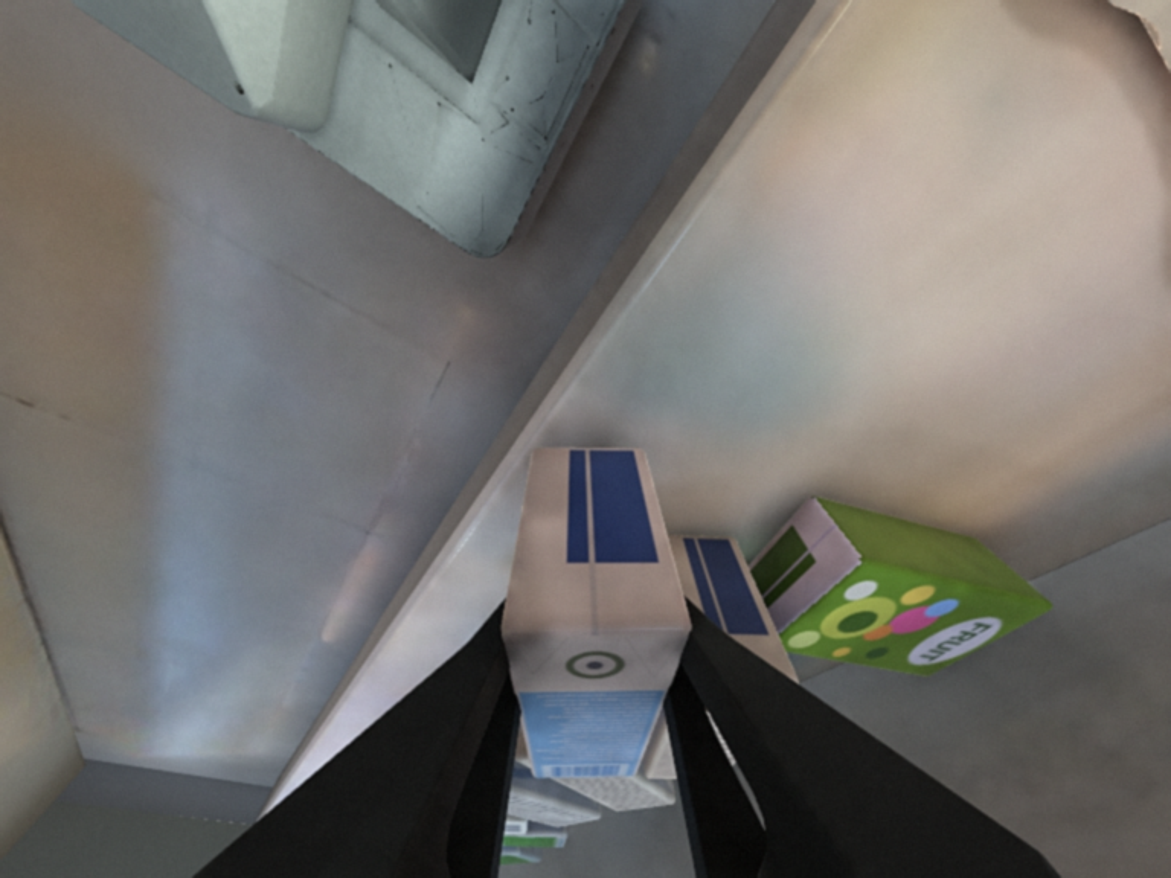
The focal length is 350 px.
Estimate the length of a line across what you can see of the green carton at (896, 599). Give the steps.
Real size ≈ 6.9 cm
Endpoints: (879, 667), (917, 523)
Size in pixels = √((917 - 879)² + (667 - 523)²) = 149 px
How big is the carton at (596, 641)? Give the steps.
Real size ≈ 11.3 cm
Endpoints: (596, 448), (596, 777)
Size in pixels = 777 - 448 = 329 px
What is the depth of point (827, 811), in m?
0.04
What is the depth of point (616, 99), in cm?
65.1
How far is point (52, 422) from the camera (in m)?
1.05
